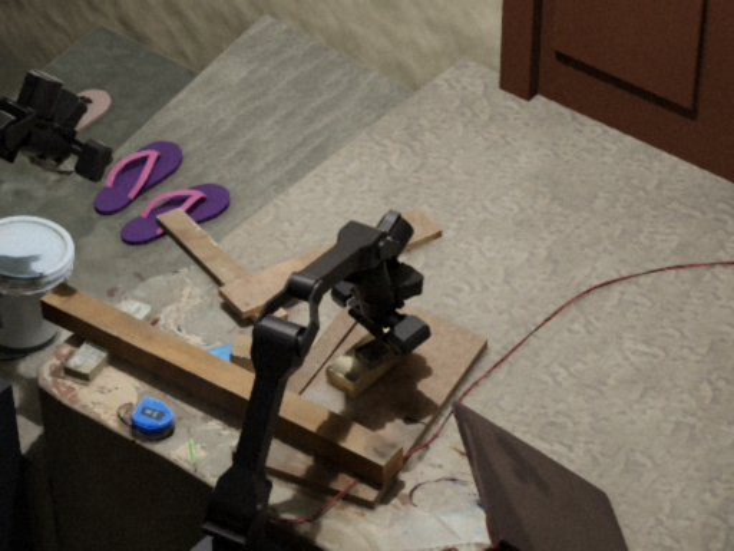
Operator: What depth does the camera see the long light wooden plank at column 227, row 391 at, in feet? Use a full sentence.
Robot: Seen from the camera, the long light wooden plank at column 227, row 391 lies at a depth of 12.5 feet.
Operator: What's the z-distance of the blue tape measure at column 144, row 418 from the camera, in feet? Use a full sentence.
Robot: Looking through the camera, the blue tape measure at column 144, row 418 is about 12.5 feet away.
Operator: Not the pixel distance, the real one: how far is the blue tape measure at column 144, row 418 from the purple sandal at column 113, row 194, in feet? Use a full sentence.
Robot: The distance of the blue tape measure at column 144, row 418 from the purple sandal at column 113, row 194 is about 2.7 feet.
